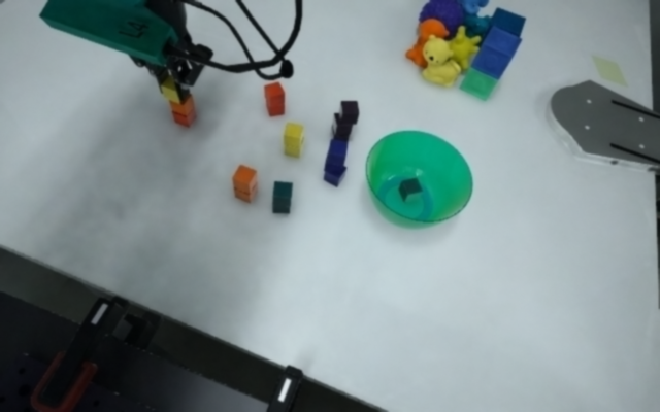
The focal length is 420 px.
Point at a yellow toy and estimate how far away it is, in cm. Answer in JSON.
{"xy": [450, 75], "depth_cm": 75.8}
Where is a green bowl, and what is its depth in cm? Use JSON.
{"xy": [452, 180], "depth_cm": 62.4}
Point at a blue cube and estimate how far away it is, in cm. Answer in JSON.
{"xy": [504, 43], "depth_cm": 69.8}
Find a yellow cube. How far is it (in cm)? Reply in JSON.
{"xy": [171, 93], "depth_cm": 60.3}
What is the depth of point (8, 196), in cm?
58.3
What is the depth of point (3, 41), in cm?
71.9
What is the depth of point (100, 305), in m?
0.382
